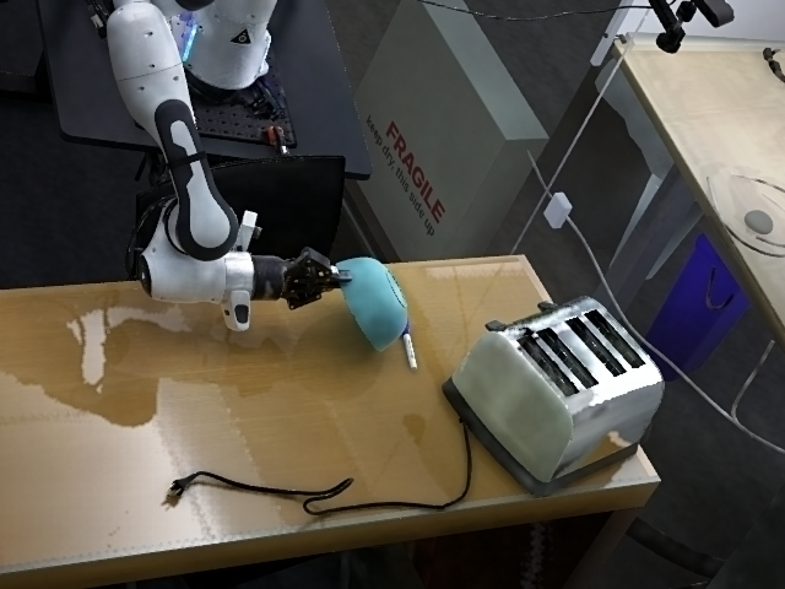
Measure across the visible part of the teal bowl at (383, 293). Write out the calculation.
True span: about 15.6 cm
Endpoints: (354, 257), (395, 339)
Apparent span = sqrt((395 - 354)^2 + (339 - 257)^2) = 92 px
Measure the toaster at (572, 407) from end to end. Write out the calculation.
True span: about 33.7 cm
Endpoints: (491, 321), (621, 460)
Apparent span = sqrt((621 - 491)^2 + (460 - 321)^2) = 190 px
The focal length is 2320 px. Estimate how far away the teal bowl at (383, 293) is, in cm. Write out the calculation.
Depth = focal length * true span / apparent span = 2320 * 15.6 / 92 = 393.4 cm
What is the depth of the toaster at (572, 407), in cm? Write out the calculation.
Depth = focal length * true span / apparent span = 2320 * 33.7 / 190 = 411.5 cm
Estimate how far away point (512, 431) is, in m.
3.895
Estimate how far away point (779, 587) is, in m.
4.239
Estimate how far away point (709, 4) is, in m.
3.978
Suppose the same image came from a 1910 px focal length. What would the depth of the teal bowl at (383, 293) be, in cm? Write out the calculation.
Depth = focal length * true span / apparent span = 1910 * 15.6 / 92 = 323.9 cm
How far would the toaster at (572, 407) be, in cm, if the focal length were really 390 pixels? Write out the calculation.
Depth = focal length * true span / apparent span = 390 * 33.7 / 190 = 69.2 cm
